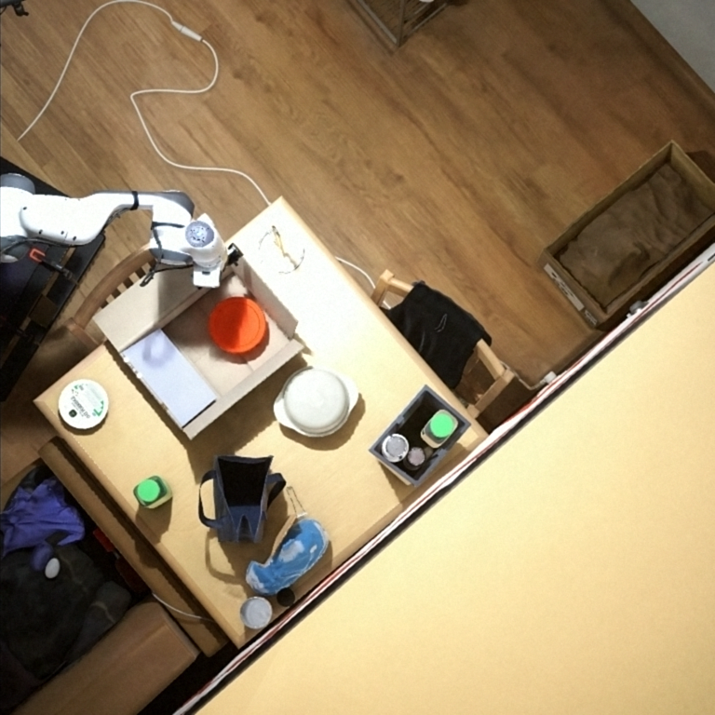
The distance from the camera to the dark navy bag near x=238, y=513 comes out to 4.27m.
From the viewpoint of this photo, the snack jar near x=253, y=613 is 4.14m away.
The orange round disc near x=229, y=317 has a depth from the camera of 4.26m.
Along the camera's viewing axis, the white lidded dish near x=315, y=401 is 4.18m out.
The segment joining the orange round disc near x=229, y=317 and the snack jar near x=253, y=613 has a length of 0.81m.
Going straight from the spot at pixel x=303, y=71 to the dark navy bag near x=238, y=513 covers 1.71m.
